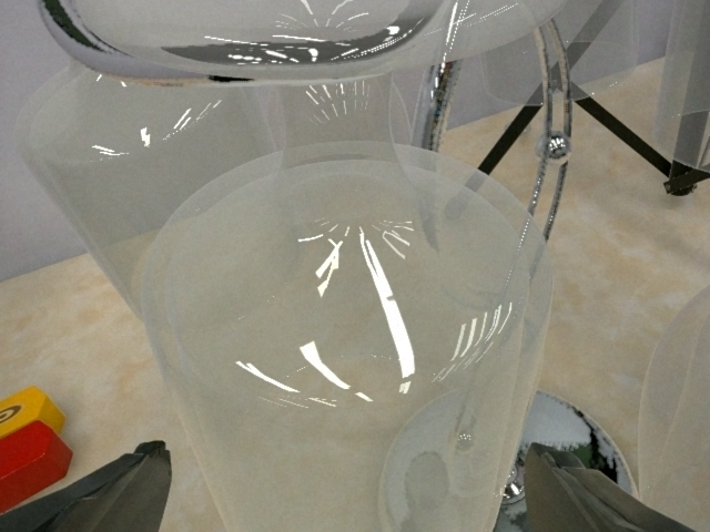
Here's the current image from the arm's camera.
Which of the surface at column 192, row 518 or the surface at column 619, row 285 is nearest the gripper's fingertips? Reply in plain English.
Out of the surface at column 192, row 518 and the surface at column 619, row 285, the TCP is closer to the surface at column 192, row 518.
please estimate depth for the surface at column 565, row 69
(in m) Reply in plain English.
The surface at column 565, row 69 has a depth from the camera of 0.210m.
